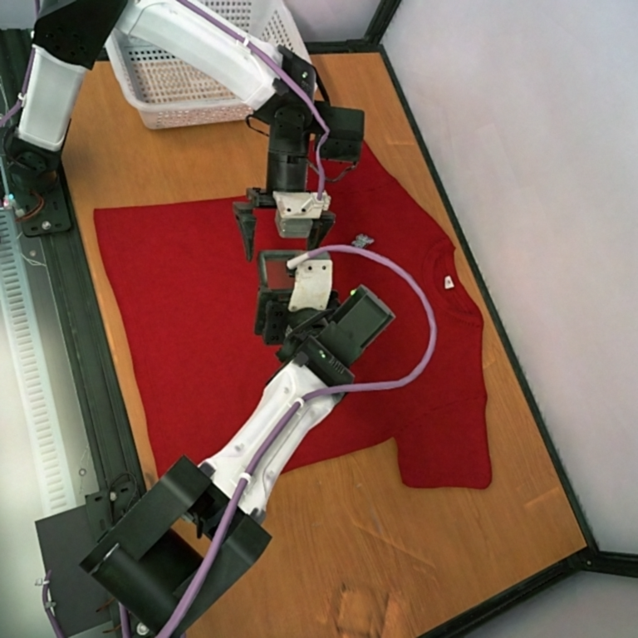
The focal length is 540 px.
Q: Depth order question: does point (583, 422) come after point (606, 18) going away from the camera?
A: Yep.
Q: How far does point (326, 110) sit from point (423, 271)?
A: Roughly 44 centimetres in a straight line.
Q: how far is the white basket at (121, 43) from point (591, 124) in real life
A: Approximately 83 centimetres.
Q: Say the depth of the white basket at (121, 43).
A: Roughly 101 centimetres from the viewpoint.
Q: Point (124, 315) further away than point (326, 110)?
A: Yep.
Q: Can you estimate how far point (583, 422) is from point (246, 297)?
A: I get 65 centimetres.
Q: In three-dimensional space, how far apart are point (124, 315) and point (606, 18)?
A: ~84 centimetres
